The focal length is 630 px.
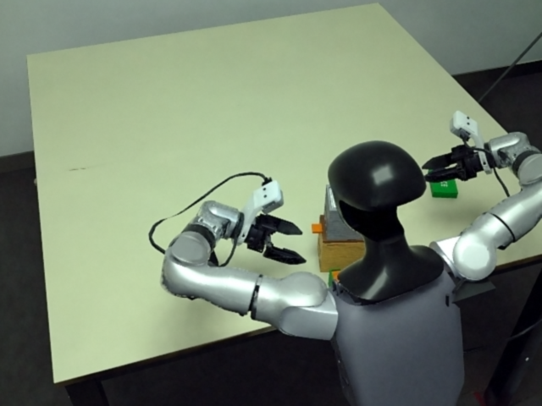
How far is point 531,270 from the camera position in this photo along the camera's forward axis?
234.3 cm

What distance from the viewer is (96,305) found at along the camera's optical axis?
1.251 metres

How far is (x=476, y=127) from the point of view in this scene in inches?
46.71

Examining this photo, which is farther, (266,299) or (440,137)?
(440,137)

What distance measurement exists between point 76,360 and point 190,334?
0.693 feet

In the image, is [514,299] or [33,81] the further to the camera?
[514,299]

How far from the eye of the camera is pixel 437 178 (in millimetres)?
1241

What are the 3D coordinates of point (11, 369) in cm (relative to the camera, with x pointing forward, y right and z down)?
(202.4, -83.2, 53.4)

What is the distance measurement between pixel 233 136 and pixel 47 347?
3.313 feet

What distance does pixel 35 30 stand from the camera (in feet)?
7.788

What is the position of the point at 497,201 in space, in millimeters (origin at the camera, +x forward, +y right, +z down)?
(1480, 531, -3)

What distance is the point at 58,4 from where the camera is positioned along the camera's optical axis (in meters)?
2.337

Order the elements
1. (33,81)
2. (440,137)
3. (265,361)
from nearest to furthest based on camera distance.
(440,137) → (33,81) → (265,361)

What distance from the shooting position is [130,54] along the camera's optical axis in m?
1.956

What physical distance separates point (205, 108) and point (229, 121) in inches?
3.55

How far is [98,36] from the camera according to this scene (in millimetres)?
2467

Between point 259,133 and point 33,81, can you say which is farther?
point 33,81

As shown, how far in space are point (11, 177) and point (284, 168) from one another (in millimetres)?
1620

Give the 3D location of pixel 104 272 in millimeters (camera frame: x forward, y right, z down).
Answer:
(1313, -346, 145)

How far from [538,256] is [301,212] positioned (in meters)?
0.521

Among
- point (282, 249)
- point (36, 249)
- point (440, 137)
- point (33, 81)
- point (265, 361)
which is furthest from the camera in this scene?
point (36, 249)

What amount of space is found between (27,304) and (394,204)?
175.7 cm

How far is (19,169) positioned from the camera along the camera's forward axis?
8.996ft
